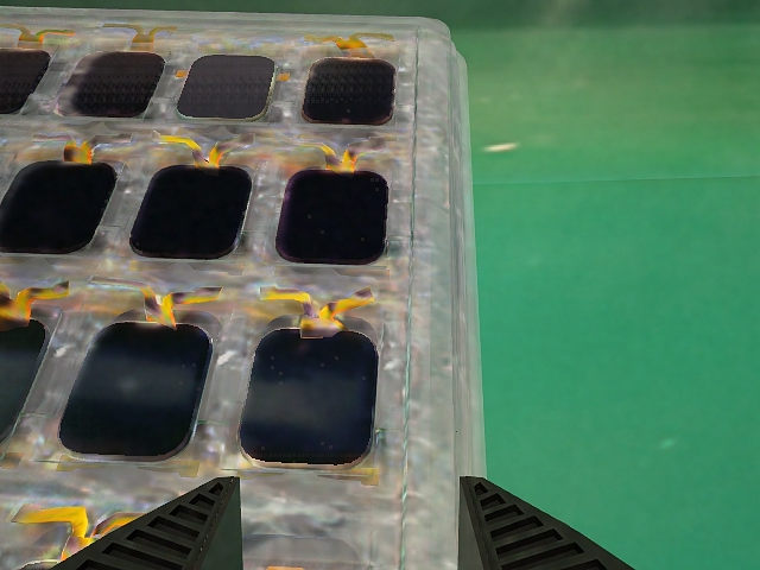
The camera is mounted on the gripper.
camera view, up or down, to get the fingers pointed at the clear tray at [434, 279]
up

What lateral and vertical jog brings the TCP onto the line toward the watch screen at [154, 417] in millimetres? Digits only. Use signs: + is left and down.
+55, -2

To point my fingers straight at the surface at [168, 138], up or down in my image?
up

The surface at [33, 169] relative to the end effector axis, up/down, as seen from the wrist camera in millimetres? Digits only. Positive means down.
-65

